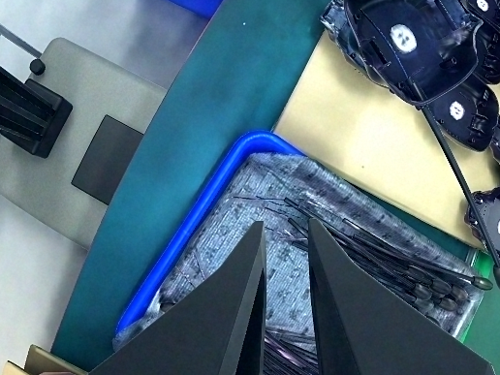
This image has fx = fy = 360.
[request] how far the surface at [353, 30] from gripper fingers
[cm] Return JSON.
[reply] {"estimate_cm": 14.0}
